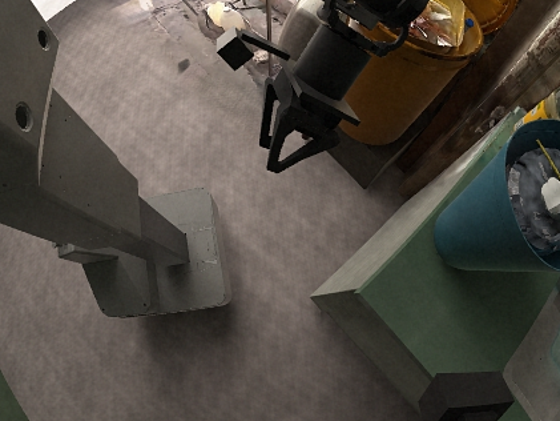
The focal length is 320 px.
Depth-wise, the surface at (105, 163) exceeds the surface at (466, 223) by 136 mm.
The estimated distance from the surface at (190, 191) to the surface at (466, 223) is 1114 mm.
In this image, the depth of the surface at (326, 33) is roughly 251 mm.
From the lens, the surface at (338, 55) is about 254 mm away.
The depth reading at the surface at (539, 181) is 349 mm.
